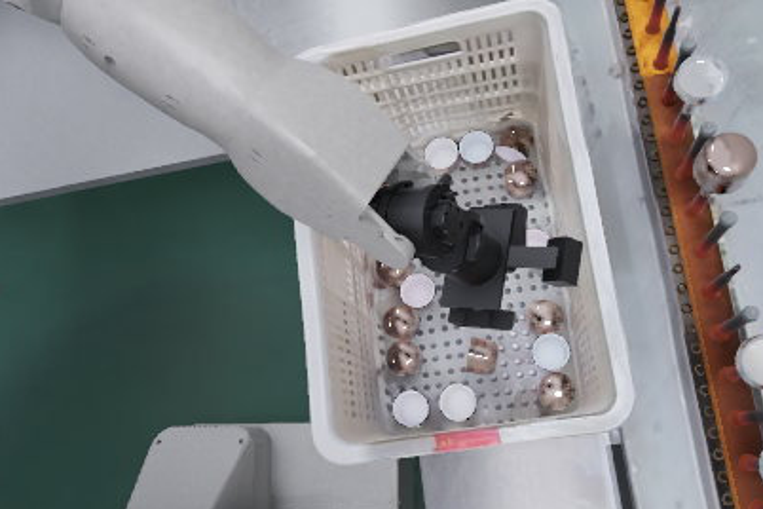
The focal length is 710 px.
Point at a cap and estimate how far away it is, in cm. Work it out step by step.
Pixel: (416, 287)
Endpoints: (400, 292), (436, 292)
Size in pixels = 436 - 400 = 36 px
Actual size: about 5.7 cm
Depth = focal length * actual size / size in pixels = 710 * 5.7 / 36 = 112.4 cm
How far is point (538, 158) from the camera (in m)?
1.14
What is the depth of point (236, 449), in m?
1.41
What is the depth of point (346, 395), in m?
0.89
